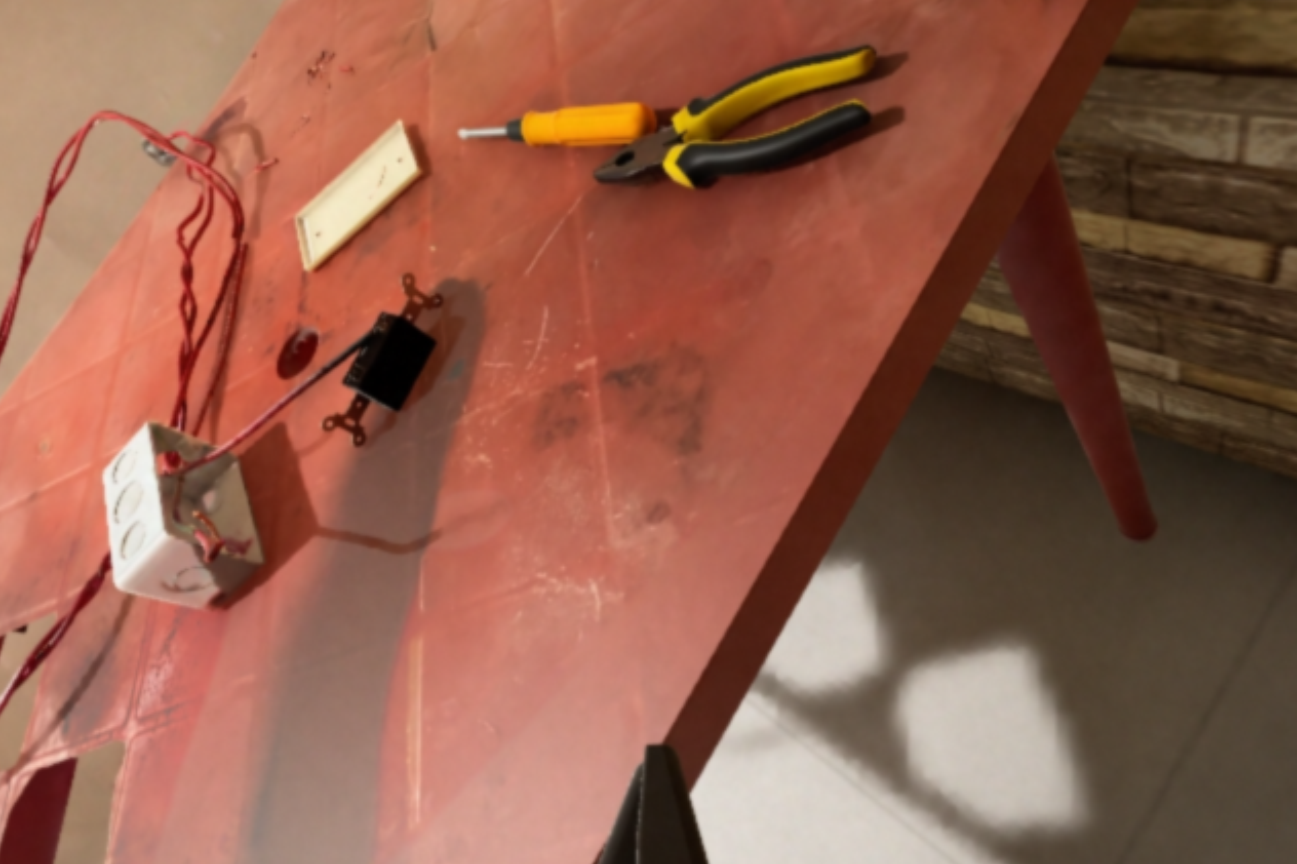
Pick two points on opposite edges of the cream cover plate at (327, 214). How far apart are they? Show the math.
Actual size: about 11.7 cm
Edges: (300, 248), (413, 146)
Apparent size = sqrt((413 - 300)^2 + (248 - 146)^2) = 152 px
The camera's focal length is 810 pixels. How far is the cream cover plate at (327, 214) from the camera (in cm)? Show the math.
Distance from the camera = focal length * actual size / apparent size = 810 * 11.7 / 152 = 62.3 cm
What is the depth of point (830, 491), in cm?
34.5
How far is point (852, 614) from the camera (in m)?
1.07
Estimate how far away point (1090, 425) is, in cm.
69.2
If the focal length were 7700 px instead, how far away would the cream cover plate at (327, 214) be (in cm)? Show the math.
Distance from the camera = focal length * actual size / apparent size = 7700 * 11.7 / 152 = 592.7 cm
